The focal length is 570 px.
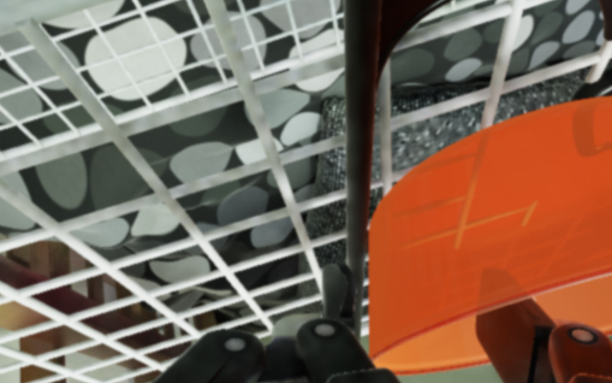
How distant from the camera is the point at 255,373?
4.24 inches

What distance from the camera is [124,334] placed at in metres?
0.206

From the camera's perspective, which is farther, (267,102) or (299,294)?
(299,294)

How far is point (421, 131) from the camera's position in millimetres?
698

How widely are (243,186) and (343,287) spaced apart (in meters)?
0.655

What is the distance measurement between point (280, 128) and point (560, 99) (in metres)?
0.362

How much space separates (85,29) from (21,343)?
2.225ft

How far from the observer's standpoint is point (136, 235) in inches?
30.10

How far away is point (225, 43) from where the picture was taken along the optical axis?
0.096 metres

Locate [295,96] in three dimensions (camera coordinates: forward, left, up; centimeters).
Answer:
(66.5, 1.3, 11.0)

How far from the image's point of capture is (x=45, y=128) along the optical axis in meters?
0.621

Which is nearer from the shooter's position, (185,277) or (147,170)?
(147,170)

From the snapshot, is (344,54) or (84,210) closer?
(344,54)

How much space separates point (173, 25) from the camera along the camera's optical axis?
0.545 meters

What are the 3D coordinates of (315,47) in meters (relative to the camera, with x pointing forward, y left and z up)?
(0.600, -0.010, 0.150)

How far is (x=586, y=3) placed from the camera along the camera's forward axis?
703mm

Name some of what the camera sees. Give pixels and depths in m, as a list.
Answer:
- white wire rack (186, 93): 0.385 m

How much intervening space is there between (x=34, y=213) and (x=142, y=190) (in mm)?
589
